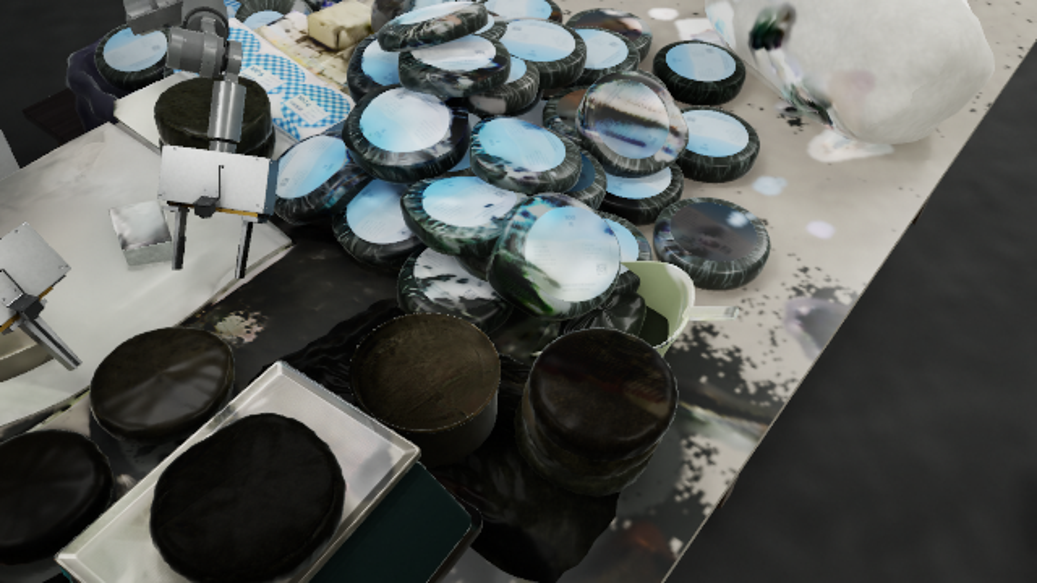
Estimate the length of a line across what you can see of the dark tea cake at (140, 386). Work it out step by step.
Physical size ≈ 19.0 cm
Edge pixels: (90, 386), (232, 386)
Size in the image = 232 - 90 = 142 px
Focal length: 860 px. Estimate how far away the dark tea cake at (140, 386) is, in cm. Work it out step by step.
Distance from the camera = focal length * physical size / size in the image = 860 * 19.0 / 142 = 115.1 cm
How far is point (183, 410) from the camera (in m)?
1.179
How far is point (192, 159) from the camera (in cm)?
128.3
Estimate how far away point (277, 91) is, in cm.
168.3
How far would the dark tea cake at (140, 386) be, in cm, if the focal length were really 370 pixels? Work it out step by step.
Distance from the camera = focal length * physical size / size in the image = 370 * 19.0 / 142 = 49.5 cm
